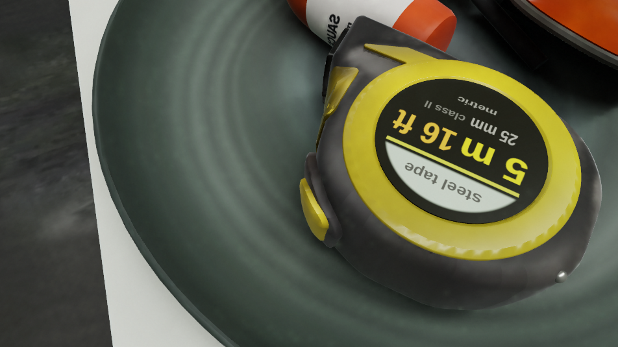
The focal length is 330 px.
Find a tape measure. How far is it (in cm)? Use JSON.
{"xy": [496, 185], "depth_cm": 7.4}
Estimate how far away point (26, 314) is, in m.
0.81
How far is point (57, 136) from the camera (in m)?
1.05
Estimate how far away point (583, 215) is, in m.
0.07
